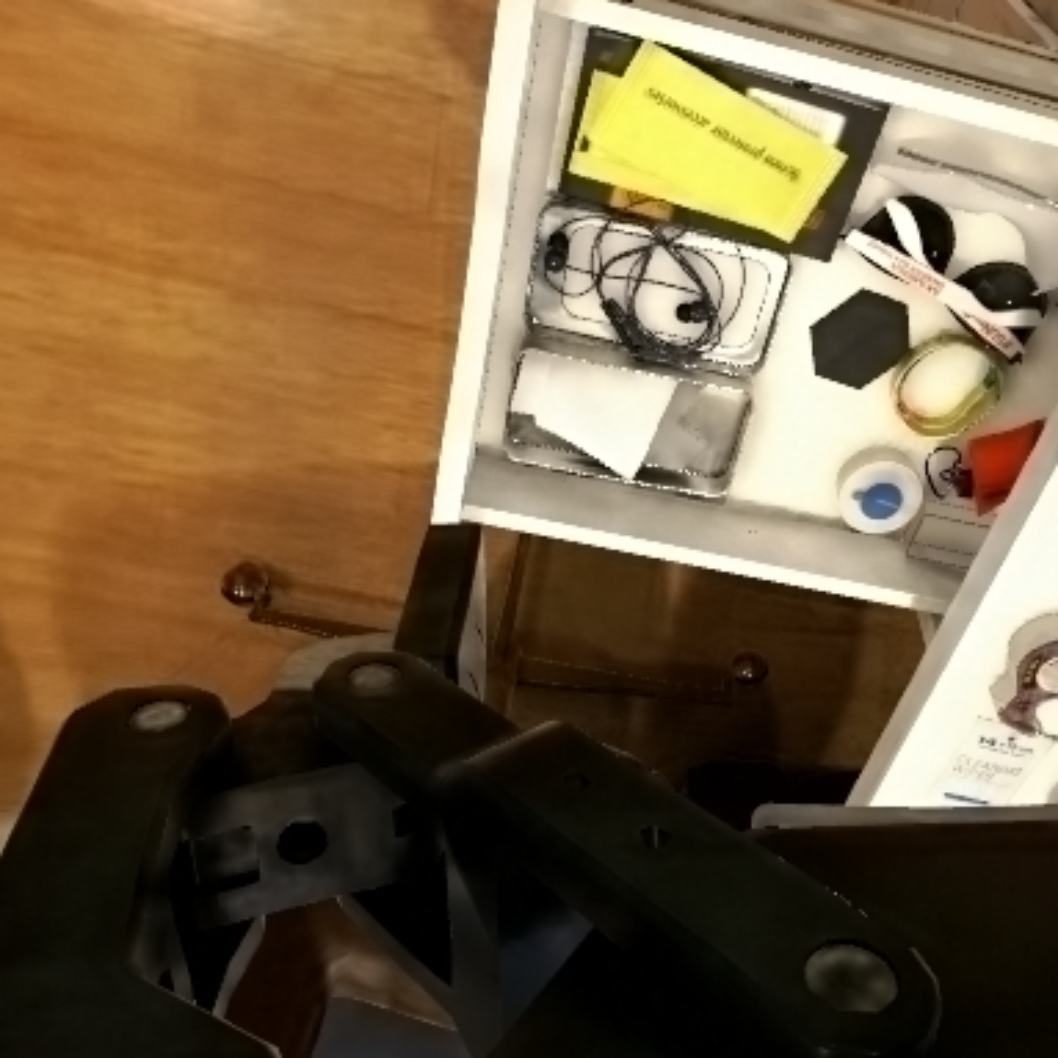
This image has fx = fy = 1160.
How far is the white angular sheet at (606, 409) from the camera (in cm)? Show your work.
Physical size ≈ 9.3 cm
Edges: (519, 370), (654, 431)
Size in the image = √((654 − 519)² + (431 − 370)²) = 148 px
Distance from the camera = focal length × physical size / size in the image = 1160 × 9.3 / 148 = 72.9 cm
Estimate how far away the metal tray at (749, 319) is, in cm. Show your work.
Physical size ≈ 15.4 cm
Edges: (530, 264), (778, 317)
Size in the image = √((778 − 530)² + (317 − 264)²) = 254 px
Distance from the camera = focal length × physical size / size in the image = 1160 × 15.4 / 254 = 70.3 cm
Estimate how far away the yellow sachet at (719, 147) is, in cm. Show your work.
Physical size ≈ 12.8 cm
Edges: (616, 87), (816, 204)
Size in the image = √((816 − 616)² + (204 − 87)²) = 232 px
Distance from the camera = focal length × physical size / size in the image = 1160 × 12.8 / 232 = 64.0 cm
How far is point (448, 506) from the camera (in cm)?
69.8
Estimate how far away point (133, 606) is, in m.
1.65
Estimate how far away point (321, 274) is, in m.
1.33
